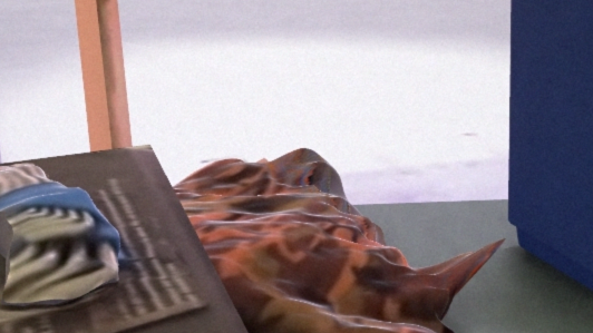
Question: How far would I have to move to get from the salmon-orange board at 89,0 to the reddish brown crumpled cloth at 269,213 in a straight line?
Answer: Around 21 centimetres.

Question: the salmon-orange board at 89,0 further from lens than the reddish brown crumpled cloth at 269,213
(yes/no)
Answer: Yes.

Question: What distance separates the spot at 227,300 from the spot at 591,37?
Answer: Around 19 centimetres.

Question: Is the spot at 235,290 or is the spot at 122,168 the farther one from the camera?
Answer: The spot at 122,168.

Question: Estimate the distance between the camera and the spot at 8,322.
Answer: Around 41 centimetres.

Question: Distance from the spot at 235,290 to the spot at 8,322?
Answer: Around 10 centimetres.

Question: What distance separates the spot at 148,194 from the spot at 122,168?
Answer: Around 4 centimetres.

